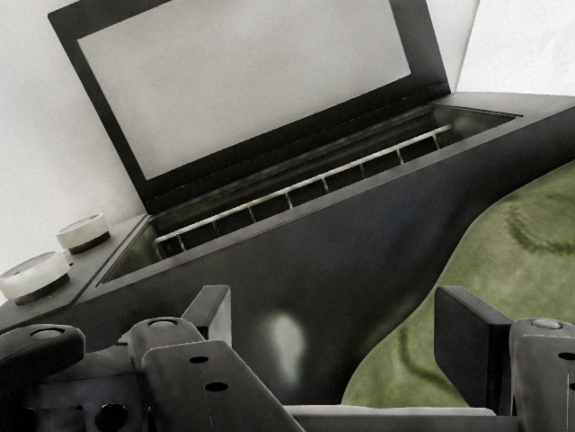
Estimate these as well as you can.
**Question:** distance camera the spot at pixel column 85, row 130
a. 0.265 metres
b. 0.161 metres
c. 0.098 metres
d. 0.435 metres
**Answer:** d

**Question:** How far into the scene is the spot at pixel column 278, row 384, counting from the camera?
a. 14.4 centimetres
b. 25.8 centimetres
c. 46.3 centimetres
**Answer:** b

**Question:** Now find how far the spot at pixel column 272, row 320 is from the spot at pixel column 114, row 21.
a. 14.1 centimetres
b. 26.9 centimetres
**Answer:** b

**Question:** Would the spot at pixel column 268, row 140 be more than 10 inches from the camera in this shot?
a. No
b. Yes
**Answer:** b

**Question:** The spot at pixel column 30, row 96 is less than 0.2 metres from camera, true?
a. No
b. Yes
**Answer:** a

